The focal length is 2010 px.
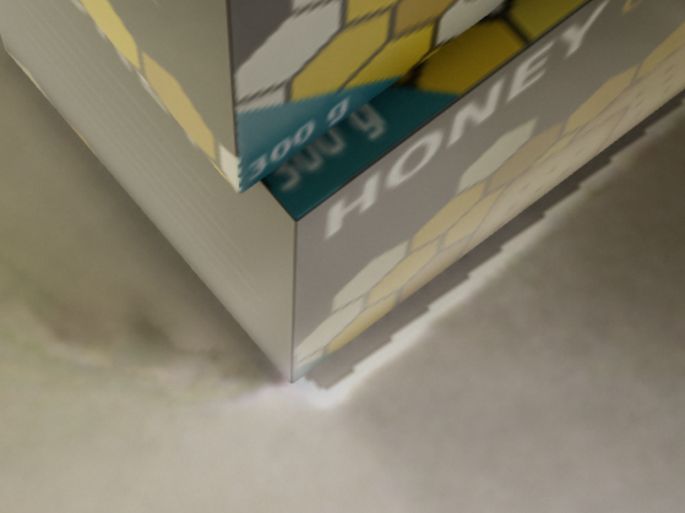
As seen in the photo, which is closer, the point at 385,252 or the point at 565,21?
the point at 565,21

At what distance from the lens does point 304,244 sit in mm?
321

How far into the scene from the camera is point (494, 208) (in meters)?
0.400

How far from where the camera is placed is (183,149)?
34.2 cm

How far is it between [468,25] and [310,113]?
0.110ft

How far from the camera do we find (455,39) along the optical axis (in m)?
0.316

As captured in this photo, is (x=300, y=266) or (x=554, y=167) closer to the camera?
(x=300, y=266)

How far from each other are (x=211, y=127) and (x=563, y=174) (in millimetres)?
143

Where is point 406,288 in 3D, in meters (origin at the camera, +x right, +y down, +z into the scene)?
(0.013, 0.006, 0.405)

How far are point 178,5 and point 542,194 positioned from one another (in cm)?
17.1

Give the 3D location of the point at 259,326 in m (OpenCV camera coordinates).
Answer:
(-0.016, 0.014, 0.392)

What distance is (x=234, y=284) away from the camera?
1.263 ft

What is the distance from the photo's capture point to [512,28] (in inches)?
12.49

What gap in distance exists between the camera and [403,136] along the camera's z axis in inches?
12.25

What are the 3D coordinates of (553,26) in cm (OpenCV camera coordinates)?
(3.3, -3.6, 31.8)

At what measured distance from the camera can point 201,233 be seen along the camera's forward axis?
1.244 feet

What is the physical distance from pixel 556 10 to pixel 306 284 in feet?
0.212

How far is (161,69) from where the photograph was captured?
0.970 feet

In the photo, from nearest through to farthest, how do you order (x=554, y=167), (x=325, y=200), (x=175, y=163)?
1. (x=325, y=200)
2. (x=175, y=163)
3. (x=554, y=167)

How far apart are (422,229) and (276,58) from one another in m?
0.107

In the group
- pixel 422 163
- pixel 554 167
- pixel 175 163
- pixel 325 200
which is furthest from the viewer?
pixel 554 167

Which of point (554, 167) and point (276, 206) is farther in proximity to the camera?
point (554, 167)
